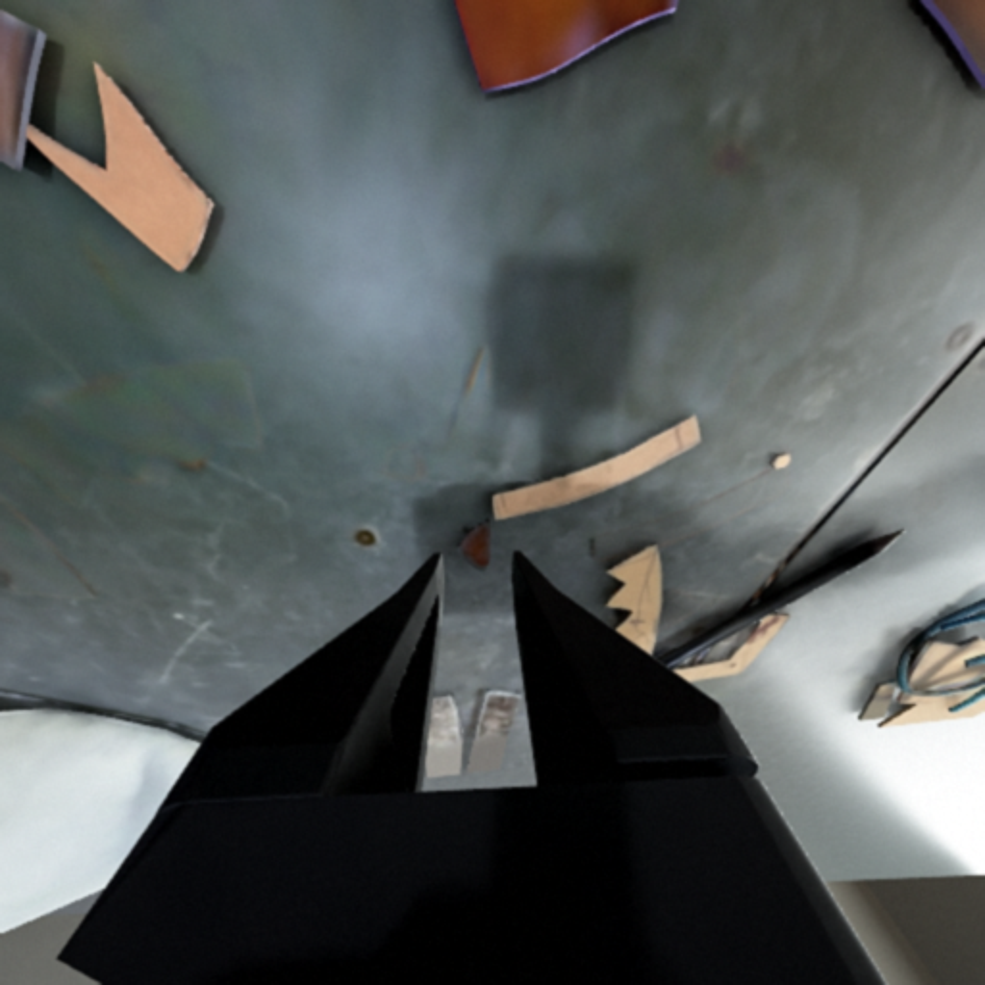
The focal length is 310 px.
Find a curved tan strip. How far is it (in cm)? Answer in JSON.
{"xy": [591, 478], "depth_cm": 12.7}
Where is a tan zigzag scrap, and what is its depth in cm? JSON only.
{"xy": [637, 581], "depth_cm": 15.7}
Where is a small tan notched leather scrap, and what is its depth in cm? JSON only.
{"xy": [147, 174], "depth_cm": 7.6}
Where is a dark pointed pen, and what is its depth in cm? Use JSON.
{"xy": [855, 560], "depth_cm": 15.5}
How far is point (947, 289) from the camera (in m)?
0.105
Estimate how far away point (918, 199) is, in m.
0.093
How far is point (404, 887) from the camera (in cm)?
3.0
